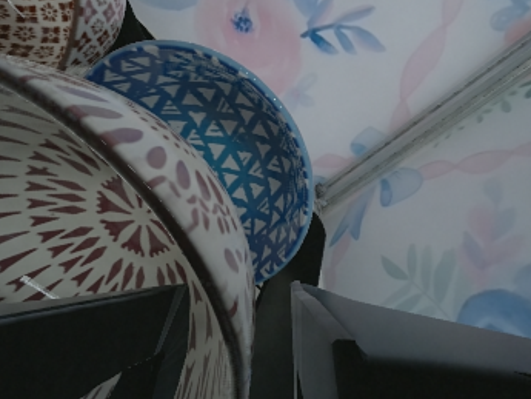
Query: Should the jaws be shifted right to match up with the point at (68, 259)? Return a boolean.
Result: False
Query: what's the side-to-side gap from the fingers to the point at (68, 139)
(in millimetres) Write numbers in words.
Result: Left fifty-eight millimetres.
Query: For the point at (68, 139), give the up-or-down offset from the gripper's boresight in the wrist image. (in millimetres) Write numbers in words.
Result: Up forty-two millimetres.
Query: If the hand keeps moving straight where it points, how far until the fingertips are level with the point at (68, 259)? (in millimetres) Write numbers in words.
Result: Forty-four millimetres.
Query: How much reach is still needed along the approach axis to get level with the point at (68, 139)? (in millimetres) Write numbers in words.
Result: Twenty-six millimetres.
